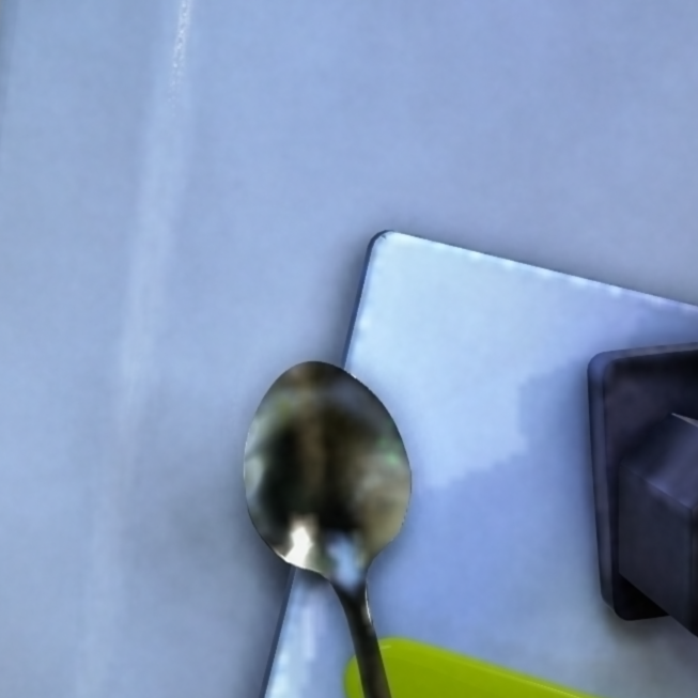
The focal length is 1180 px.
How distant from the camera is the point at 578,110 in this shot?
26.9 centimetres

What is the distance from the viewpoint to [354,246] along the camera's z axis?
0.266m

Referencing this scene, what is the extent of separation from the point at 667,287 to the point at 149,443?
0.412ft

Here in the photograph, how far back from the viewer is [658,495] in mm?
245

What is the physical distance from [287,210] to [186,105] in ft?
0.105

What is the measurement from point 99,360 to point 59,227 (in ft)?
0.100

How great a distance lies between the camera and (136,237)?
256 millimetres

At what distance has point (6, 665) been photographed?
0.870 feet

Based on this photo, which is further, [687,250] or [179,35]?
[687,250]

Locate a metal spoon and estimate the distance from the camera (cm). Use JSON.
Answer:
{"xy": [303, 495], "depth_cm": 26.2}

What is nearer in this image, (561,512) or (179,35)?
(179,35)

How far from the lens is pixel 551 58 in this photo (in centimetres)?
26.6

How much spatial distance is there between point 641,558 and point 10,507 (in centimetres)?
13.8

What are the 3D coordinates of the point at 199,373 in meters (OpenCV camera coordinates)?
(-0.034, 0.006, 0.265)

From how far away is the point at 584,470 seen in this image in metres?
0.274

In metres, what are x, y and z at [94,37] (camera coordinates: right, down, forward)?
(-0.054, -0.067, 0.248)

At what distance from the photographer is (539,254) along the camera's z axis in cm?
27.3
